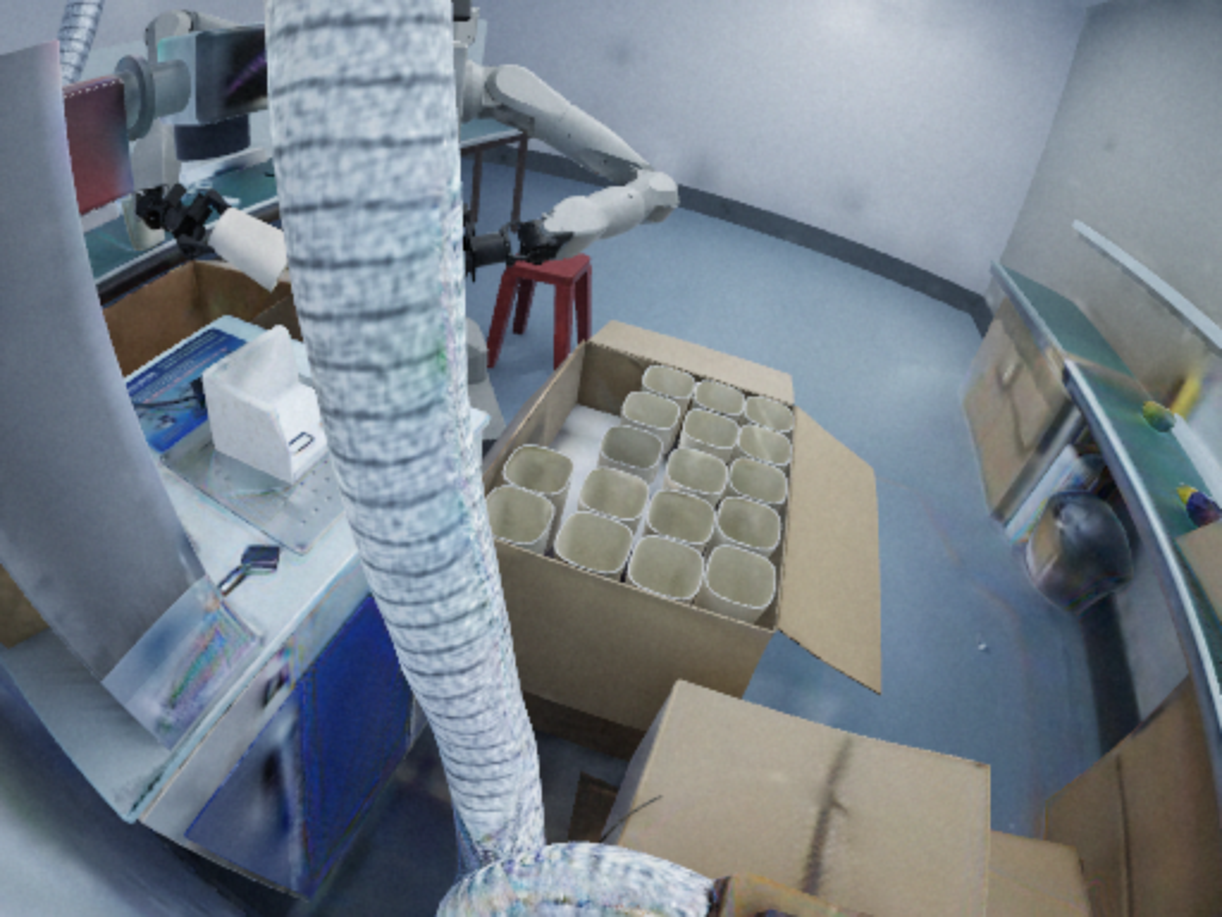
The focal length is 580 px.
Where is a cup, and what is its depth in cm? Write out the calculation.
Pixel: (621, 490)
Edges: (582, 481), (644, 510)
Size in pixels = sqrt((644 - 582)**2 + (510 - 481)**2) = 68 px
Real size ~ 11.4 cm
Depth = focal length * real size / size in pixels = 580 * 11.4 / 68 = 97.2 cm
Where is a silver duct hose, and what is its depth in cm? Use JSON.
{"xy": [361, 75], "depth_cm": 25.2}
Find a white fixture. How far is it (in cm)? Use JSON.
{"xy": [285, 409], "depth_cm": 75.8}
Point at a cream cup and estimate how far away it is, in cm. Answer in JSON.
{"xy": [263, 259], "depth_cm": 90.3}
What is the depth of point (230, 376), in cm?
65.8
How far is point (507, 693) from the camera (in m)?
0.576
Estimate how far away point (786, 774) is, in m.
0.628
